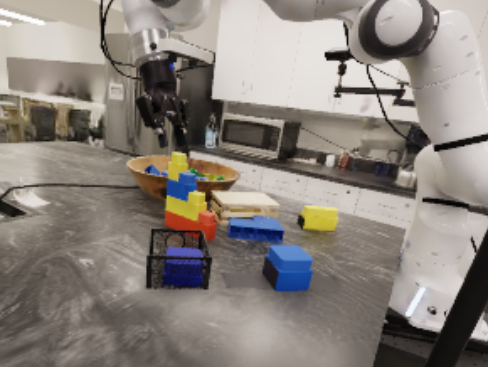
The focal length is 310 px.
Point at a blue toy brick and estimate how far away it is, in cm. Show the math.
Position in the image: (297, 263)
Edge pixels: (262, 268), (310, 268)
Apparent size = 310 − 262 = 48 px
True size ≈ 8.4 cm
Distance from the camera = focal length × true size / apparent size = 310 × 8.4 / 48 = 54.2 cm
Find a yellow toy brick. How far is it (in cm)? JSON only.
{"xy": [190, 206], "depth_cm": 69.3}
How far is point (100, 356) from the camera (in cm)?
36.0
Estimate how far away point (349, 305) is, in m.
0.52
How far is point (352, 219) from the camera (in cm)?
98.7
